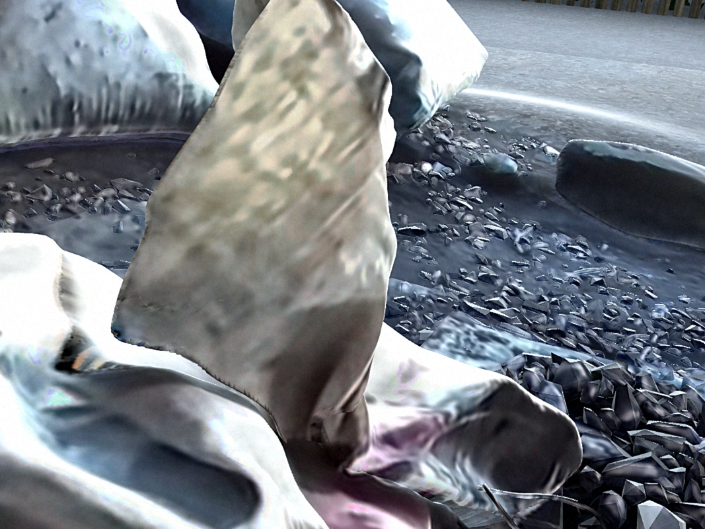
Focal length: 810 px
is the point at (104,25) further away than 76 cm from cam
Yes
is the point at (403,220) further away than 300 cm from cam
No
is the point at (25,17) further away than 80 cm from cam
Yes
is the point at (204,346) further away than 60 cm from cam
No
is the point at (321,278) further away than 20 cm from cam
Yes
